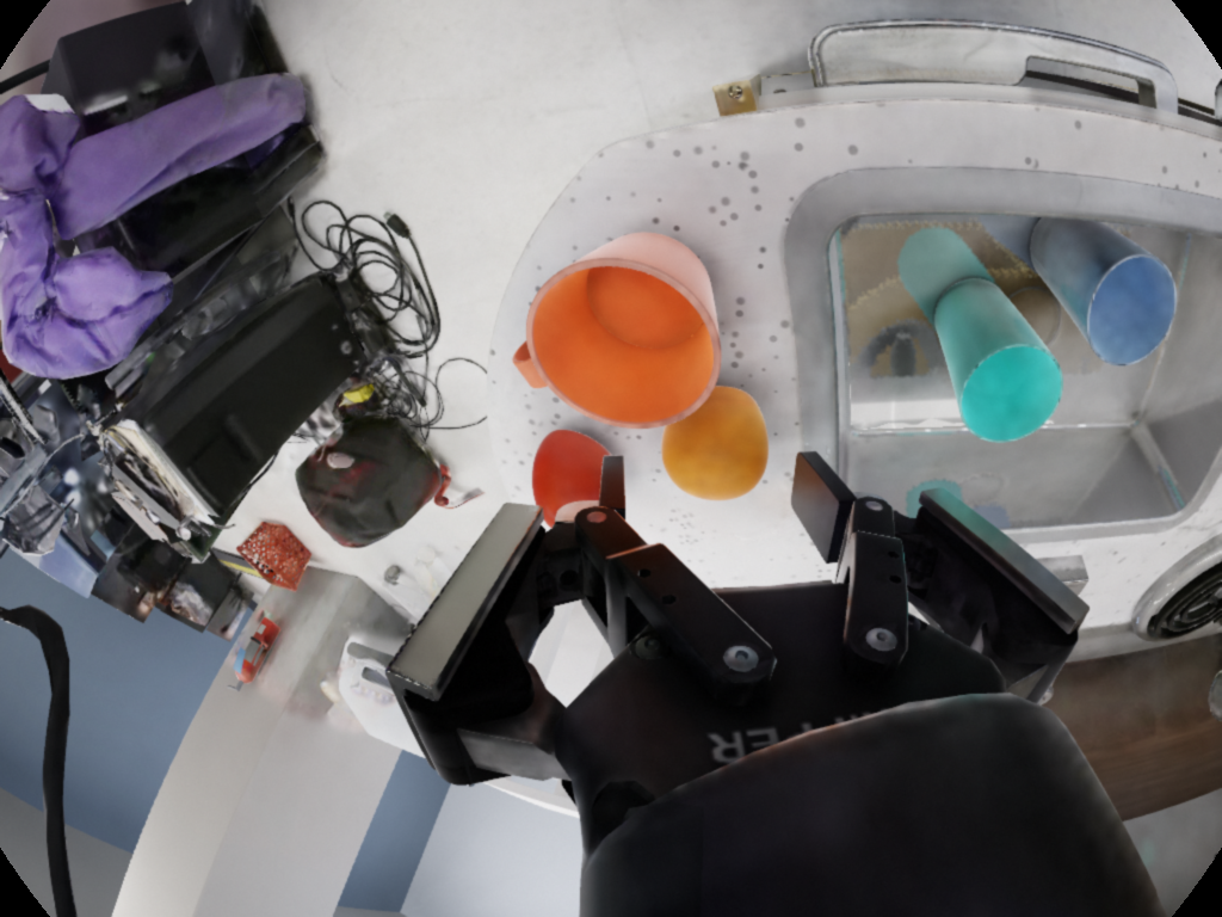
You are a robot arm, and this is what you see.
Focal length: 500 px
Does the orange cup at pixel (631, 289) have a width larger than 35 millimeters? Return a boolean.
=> True
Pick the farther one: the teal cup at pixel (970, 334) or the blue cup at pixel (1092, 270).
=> teal cup
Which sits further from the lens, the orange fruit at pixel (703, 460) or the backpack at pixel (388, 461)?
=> backpack
